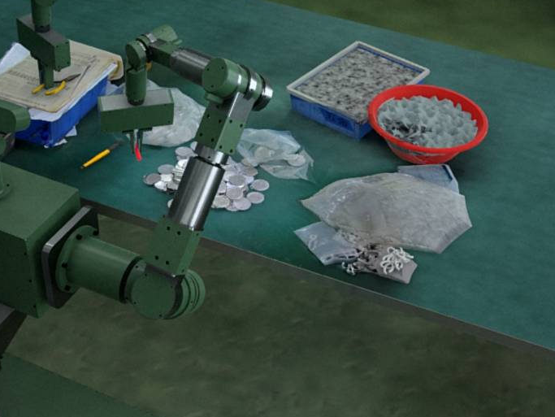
### camera to the plastic bag seen at 350,203 distance pls
About 6.6 ft

### What is the depth value of the point at 35,306?
About 5.5 ft

### What distance is the red bucket seen at 429,93 from the camera at?
About 7.7 ft

### I need the actual distance from the red bucket seen at 429,93 to the flat bag seen at 327,249, not the on-screen one.
About 2.0 ft

### How far is the flat bag seen at 327,249 from me, looking through this camera?
About 6.4 ft

